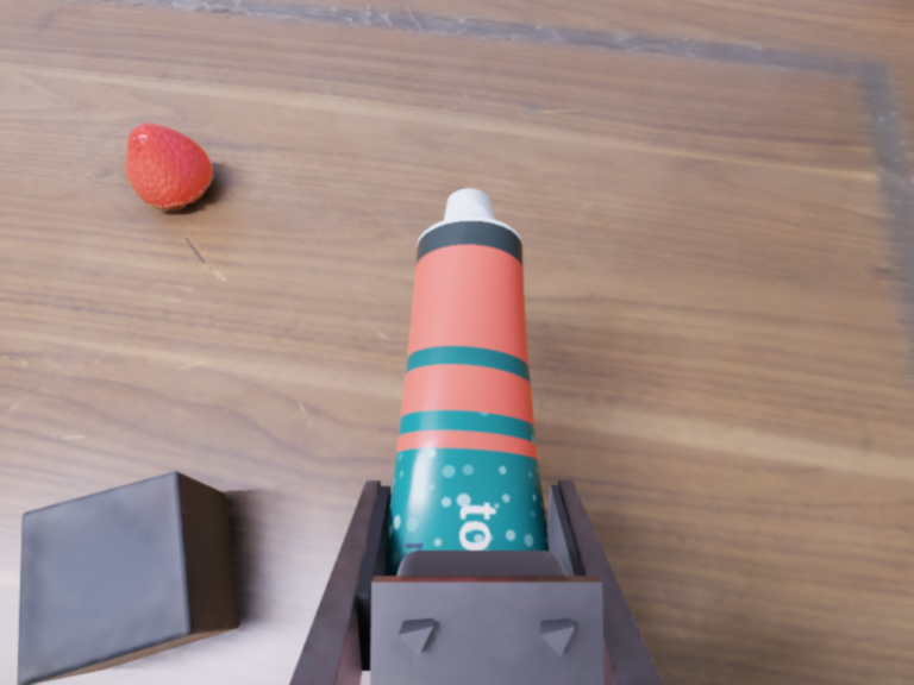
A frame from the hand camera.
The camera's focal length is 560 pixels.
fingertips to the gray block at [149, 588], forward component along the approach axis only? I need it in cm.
Still 1.3 cm.
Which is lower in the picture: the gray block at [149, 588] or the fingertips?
The gray block at [149, 588] is lower in the picture.
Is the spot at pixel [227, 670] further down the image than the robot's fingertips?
Yes.
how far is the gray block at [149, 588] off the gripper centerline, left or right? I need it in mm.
I'd say 107 mm to the left.
